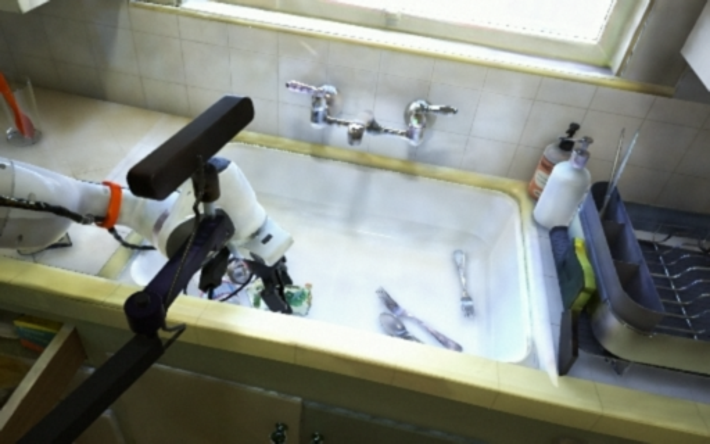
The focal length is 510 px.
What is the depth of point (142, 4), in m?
1.077
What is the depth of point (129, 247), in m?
0.895
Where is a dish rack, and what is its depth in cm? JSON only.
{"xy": [642, 325], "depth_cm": 72.1}
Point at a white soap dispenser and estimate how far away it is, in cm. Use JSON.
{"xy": [559, 212], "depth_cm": 102.3}
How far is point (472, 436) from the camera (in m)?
0.898
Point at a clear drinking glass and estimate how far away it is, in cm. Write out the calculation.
Position in the image: (18, 120)
Endpoints: (20, 73), (20, 145)
Size in pixels = 145 - 73 = 72 px
True size: about 14.6 cm
Depth = focal length * true size / size in pixels = 510 * 14.6 / 72 = 103.4 cm
